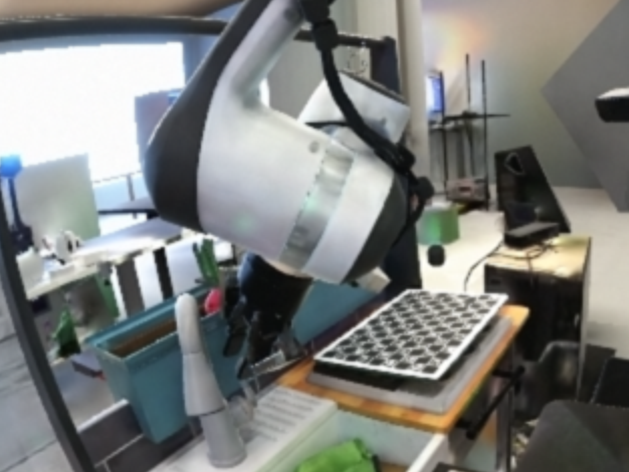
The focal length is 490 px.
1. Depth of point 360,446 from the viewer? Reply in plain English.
Estimated at 62.7 cm.
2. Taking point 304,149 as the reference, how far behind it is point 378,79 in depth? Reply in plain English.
Depth difference is 56.2 cm.
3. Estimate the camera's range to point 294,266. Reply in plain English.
Depth: 32.9 cm.
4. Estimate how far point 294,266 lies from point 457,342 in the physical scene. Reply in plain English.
They're about 40.7 cm apart.
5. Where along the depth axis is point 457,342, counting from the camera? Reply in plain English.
Point 457,342 sits about 65.3 cm away.
